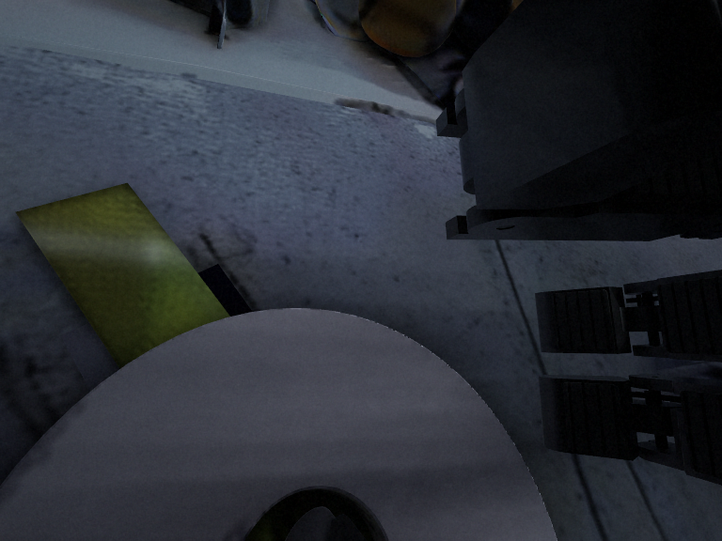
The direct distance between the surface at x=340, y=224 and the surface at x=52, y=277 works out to 10.9 centimeters.
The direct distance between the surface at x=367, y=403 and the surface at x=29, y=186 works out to 14.7 centimeters.
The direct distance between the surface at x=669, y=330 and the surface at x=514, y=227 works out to 8.3 centimeters.
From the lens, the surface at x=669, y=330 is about 10.7 centimeters away.
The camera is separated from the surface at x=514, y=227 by 6.2 centimeters.
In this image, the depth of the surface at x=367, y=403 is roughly 11.4 centimeters.
